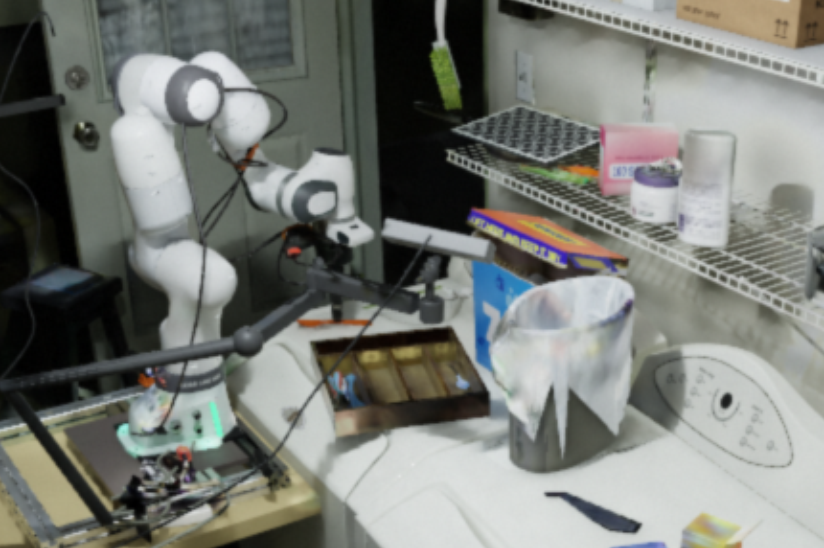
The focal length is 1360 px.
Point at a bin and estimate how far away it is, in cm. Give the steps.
Location: (545, 332)
Edges: (561, 279), (561, 470)
Apparent size = 470 − 279 = 191 px
Real size ≈ 33.6 cm
Distance from the camera = focal length × real size / apparent size = 1360 × 33.6 / 191 = 239.2 cm
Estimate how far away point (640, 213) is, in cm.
255.2
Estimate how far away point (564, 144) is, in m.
2.79
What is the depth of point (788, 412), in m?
2.27
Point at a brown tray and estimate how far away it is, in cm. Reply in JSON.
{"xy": [416, 359], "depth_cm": 269.1}
